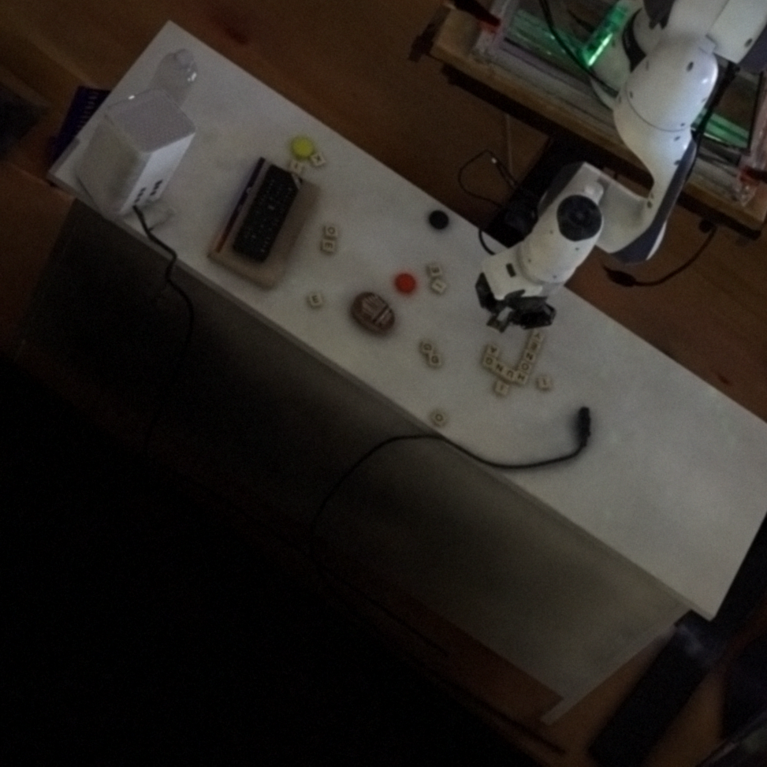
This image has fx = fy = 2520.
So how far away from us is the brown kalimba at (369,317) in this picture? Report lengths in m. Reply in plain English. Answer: Looking through the camera, the brown kalimba at (369,317) is about 3.85 m away.
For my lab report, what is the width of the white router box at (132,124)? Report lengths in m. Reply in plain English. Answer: From the image, the width of the white router box at (132,124) is estimated at 0.13 m.
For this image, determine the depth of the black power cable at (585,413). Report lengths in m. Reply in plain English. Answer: The estimated depth of the black power cable at (585,413) from the camera is 3.91 m.
